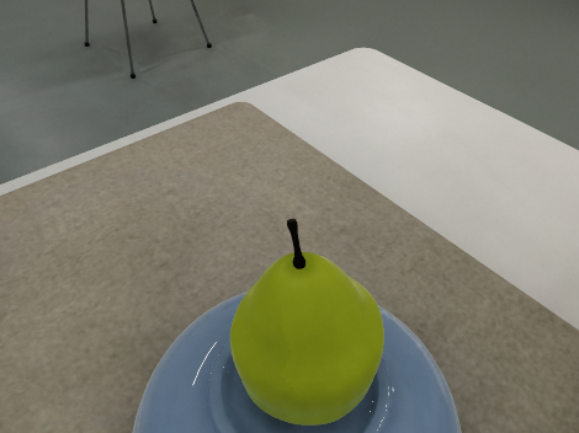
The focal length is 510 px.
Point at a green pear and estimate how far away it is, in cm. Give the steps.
Position in the image: (291, 337)
Endpoints: (266, 412), (346, 273)
Size in the image = sqrt((346 - 266)**2 + (412 - 273)**2) = 160 px
True size ~ 6.9 cm
Depth = focal length * true size / size in the image = 510 * 6.9 / 160 = 22.0 cm
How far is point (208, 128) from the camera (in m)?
0.559
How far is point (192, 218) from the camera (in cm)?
45.7
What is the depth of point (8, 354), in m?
0.354
